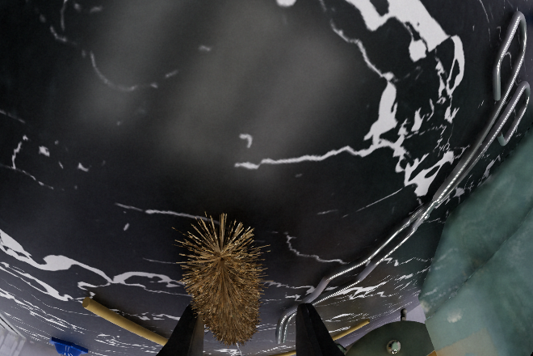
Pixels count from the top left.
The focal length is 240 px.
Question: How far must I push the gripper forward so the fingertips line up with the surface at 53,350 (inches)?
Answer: 2.6in

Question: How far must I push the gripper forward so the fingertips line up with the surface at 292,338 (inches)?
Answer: 3.1in

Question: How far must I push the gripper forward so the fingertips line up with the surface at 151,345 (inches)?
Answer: 1.6in

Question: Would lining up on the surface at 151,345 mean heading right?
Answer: Nope

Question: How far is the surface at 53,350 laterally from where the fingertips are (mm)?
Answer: Left 343mm

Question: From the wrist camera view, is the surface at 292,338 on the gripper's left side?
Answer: Nope

